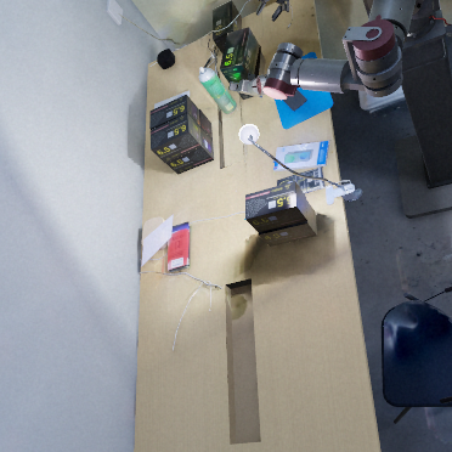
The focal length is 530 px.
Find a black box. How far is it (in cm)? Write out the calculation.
Pixel: (168, 148)
Edge pixels: (150, 150), (199, 127)
Size in pixels = sqrt((199 - 150)**2 + (150 - 127)**2) = 54 px
True size ~ 20.9 cm
Depth = focal length * true size / size in pixels = 530 * 20.9 / 54 = 205.1 cm
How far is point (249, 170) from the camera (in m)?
1.99
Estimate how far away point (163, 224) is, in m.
2.06
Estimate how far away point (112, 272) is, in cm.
194.2
